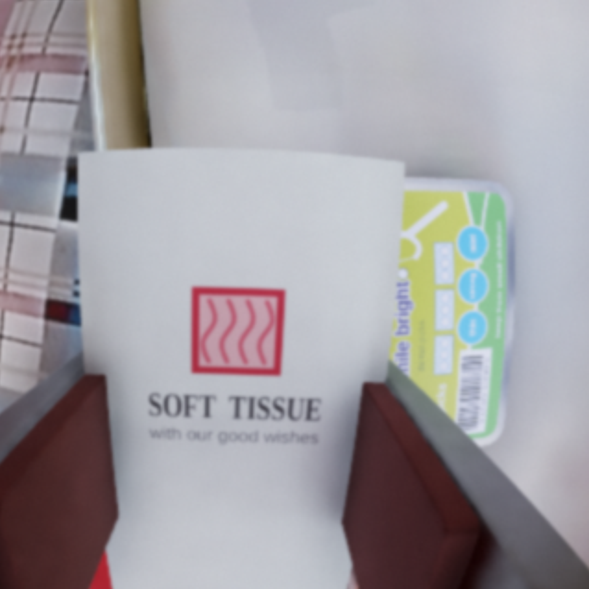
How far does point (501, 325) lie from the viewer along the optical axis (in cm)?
13.1

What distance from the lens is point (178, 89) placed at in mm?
128

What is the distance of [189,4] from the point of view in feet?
0.410

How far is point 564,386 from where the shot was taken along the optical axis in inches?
6.25

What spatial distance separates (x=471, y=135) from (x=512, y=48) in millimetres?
41

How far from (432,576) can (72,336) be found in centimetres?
14.8

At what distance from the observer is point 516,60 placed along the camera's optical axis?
0.141m

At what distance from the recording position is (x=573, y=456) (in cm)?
16.2

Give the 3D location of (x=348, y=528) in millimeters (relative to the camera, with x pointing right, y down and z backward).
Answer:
(8, 33, -61)

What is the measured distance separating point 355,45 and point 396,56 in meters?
0.013

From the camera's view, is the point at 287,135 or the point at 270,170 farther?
the point at 287,135

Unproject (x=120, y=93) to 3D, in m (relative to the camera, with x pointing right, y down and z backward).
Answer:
(-0.044, -0.056, -0.112)

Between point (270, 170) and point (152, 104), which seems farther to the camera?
point (152, 104)

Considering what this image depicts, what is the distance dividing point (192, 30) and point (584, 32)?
142 millimetres

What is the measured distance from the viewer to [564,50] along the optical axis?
5.55 inches

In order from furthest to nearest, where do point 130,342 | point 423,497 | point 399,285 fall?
point 399,285
point 130,342
point 423,497

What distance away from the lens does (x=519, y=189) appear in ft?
0.485
